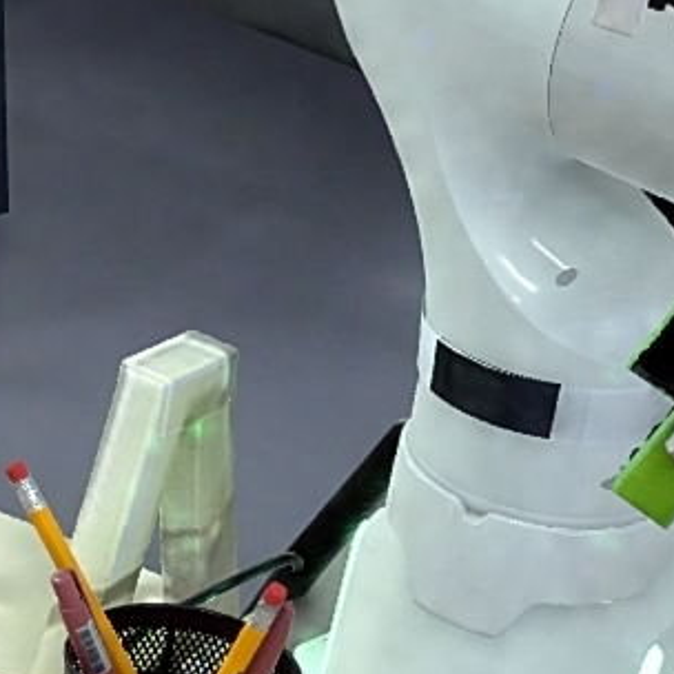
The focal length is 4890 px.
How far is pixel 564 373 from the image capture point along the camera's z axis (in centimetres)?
191.1

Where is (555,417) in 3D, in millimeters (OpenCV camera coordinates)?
(86, 32, 1918)

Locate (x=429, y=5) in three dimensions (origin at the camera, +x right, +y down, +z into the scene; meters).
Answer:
(0.036, -0.128, 1.889)

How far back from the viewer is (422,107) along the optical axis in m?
1.91

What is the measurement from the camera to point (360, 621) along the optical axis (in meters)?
2.02

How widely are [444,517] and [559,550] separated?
0.05 m

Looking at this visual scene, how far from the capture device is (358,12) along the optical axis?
191.8 cm

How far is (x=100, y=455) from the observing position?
2165mm

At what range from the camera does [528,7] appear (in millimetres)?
1864

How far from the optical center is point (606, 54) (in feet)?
6.06

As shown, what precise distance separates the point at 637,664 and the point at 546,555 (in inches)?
2.72

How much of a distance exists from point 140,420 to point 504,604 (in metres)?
0.26

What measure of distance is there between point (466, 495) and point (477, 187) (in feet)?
0.42

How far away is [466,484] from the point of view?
194.4 cm

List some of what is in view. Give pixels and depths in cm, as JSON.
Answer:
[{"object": "pencil", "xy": [249, 639], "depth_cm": 160.5}]
